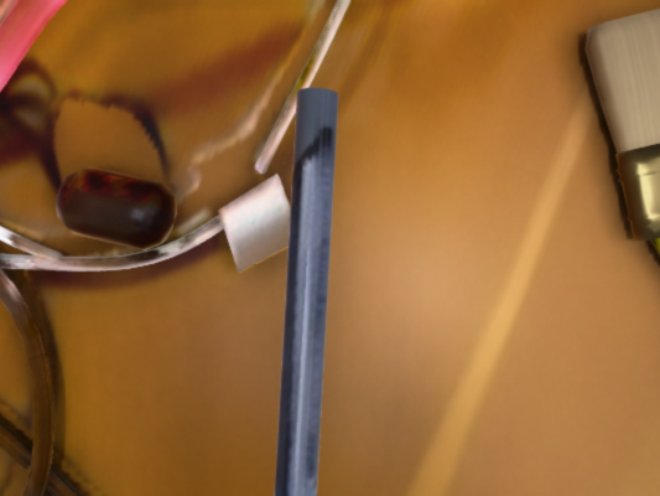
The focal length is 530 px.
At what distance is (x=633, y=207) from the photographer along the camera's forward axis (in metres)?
0.16

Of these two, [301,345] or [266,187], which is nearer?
[301,345]

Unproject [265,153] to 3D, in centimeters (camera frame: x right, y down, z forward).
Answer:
(-2.0, -2.9, 16.1)

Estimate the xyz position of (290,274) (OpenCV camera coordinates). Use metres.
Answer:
(-0.007, 0.004, 0.087)

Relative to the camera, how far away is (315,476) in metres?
0.09

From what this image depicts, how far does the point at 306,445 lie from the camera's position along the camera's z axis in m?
0.09

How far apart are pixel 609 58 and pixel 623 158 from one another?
1.14 inches

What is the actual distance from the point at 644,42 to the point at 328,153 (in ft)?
0.40

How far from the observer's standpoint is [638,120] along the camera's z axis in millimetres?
157

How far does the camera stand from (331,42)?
166mm

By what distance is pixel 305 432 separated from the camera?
0.09 meters

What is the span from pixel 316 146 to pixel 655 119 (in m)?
0.12

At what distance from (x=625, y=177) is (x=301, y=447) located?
0.427 ft

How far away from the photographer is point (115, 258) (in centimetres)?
16.3

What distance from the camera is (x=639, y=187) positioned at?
0.16m

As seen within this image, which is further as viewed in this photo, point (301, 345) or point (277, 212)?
point (277, 212)

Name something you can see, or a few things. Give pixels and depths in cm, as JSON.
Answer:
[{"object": "small silvery-white block", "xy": [250, 234], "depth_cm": 15.9}, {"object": "thin grey rod", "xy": [302, 324], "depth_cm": 8.5}, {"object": "dark reddish-brown cylinder", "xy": [91, 190], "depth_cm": 15.0}]
